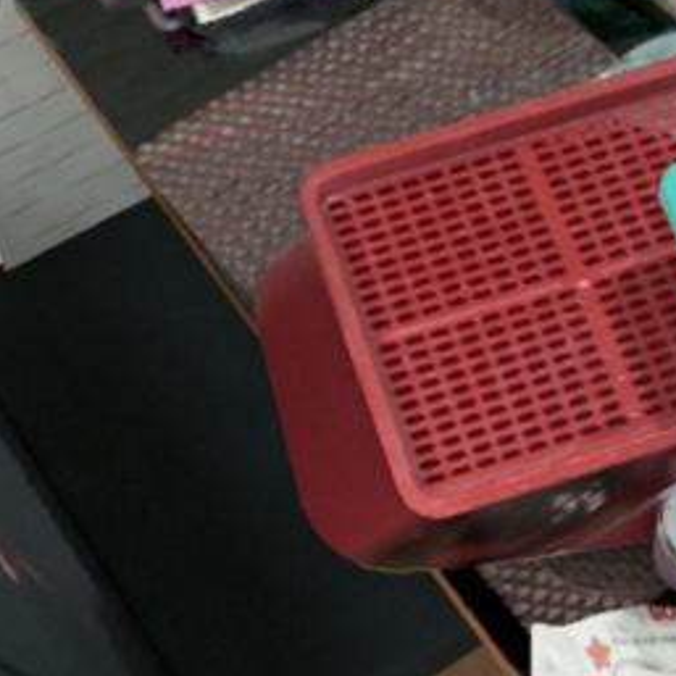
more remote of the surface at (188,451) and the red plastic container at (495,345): The surface at (188,451).
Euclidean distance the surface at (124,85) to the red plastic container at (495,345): 0.39m.
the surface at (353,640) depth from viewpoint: 1.54m.
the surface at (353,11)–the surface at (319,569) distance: 0.43m.
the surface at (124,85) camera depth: 1.41m.
